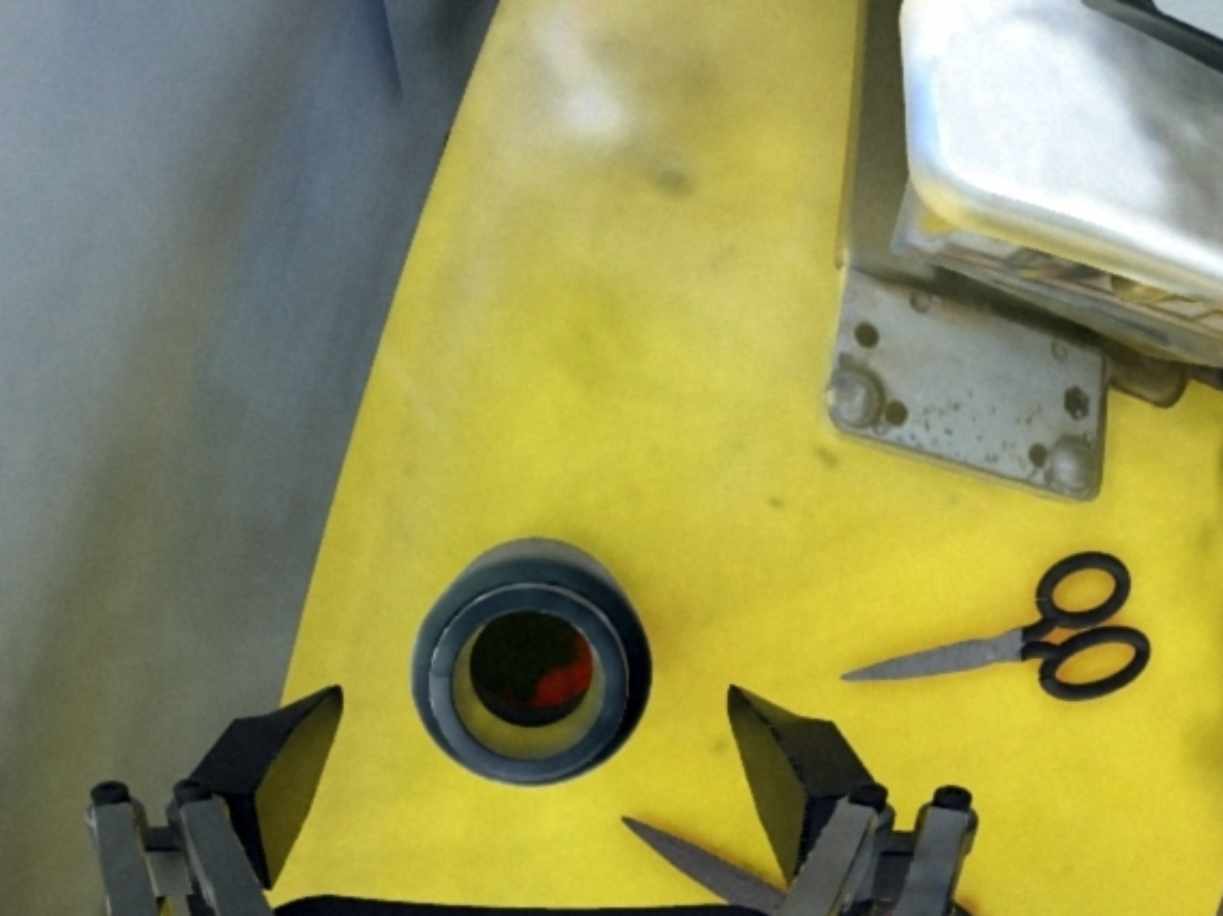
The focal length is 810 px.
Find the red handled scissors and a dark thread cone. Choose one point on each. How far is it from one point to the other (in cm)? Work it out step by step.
Red handled scissors: pixel (719, 882), depth ≈ 28.3 cm
Dark thread cone: pixel (543, 567), depth ≈ 15.4 cm
Gap in the image plane ≈ 17.0 cm
Depth gap = 28.3 - 15.4 = 12.9 cm
Straight-line distance = √(gap in the image plane² + depth gap²) = √(17.0² + 12.9²) = 21.3 cm
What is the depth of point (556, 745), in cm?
14.4
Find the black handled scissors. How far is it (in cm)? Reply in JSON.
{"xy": [979, 657], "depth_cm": 30.1}
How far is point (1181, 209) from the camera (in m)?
0.182
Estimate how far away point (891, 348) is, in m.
0.318
